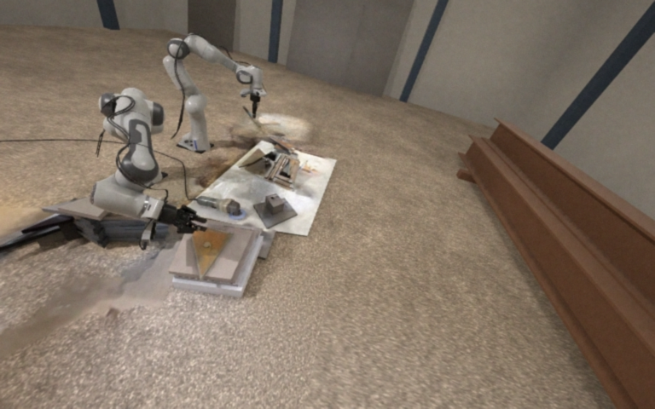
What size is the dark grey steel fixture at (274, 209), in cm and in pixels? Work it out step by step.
Actual size ≈ 19.1 cm
Opposite edges: (267, 196), (282, 222)
Size in the image = √((282 − 267)² + (222 − 196)²) = 30 px
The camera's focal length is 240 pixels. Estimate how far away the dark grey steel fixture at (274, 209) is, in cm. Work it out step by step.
Depth = focal length × actual size ÷ size in the image = 240 × 19.1 ÷ 30 = 152.8 cm
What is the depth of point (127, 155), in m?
0.764
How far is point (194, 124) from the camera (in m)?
1.742
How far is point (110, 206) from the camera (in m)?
0.755
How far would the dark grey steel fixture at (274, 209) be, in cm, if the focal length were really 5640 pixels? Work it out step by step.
Depth = focal length × actual size ÷ size in the image = 5640 × 19.1 ÷ 30 = 3590.8 cm
